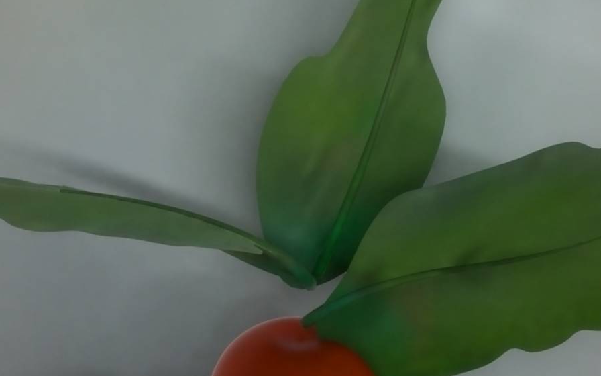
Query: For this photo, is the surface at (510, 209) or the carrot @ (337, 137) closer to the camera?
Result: surface at (510, 209)
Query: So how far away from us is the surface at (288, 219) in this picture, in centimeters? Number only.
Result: 15.9
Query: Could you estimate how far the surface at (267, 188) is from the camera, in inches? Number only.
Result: 6.1
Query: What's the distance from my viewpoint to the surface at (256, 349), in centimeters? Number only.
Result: 15.6
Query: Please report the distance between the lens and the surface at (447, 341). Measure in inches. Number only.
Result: 6.0
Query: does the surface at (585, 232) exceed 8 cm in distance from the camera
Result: yes
